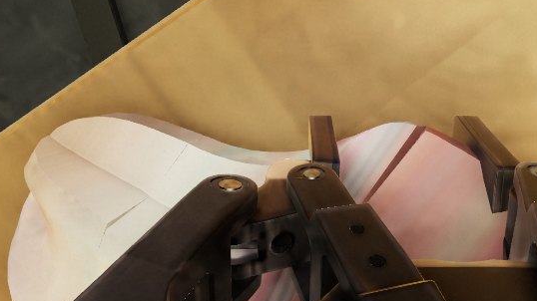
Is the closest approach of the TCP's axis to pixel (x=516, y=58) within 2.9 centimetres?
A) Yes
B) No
B) No
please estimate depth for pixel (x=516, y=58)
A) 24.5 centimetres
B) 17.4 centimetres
B) 17.4 centimetres
